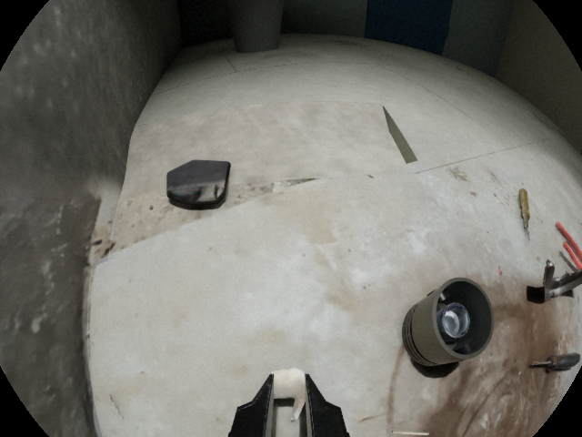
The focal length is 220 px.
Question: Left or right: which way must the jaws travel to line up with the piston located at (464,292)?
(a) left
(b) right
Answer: b

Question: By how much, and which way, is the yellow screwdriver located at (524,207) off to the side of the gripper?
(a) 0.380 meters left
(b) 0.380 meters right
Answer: b

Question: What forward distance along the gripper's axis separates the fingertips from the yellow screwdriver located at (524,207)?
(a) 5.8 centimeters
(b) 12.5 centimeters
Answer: b

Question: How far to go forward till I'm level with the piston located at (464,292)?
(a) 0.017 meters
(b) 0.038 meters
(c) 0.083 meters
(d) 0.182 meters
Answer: b

